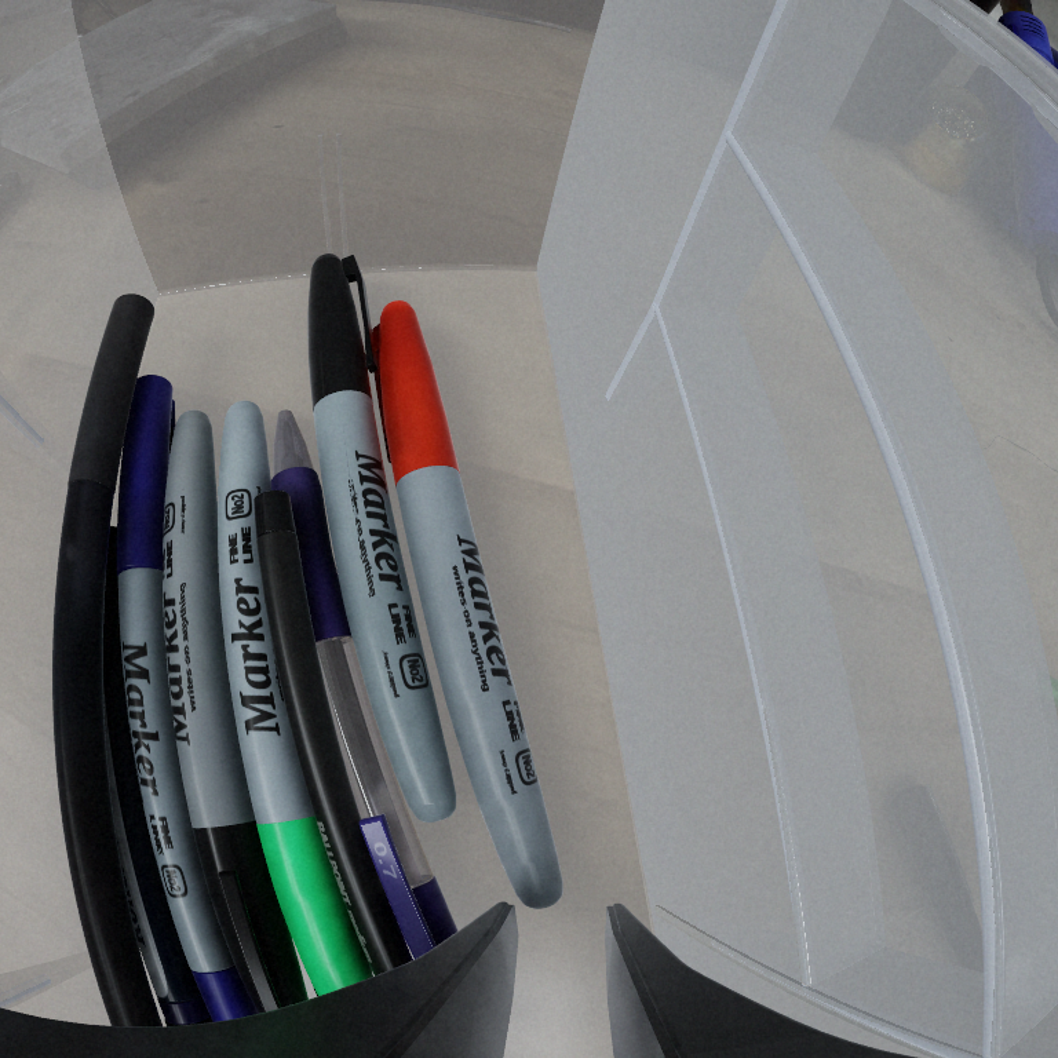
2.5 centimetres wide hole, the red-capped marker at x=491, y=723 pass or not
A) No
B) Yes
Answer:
B
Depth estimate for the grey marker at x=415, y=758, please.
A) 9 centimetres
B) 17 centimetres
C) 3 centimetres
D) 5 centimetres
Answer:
A
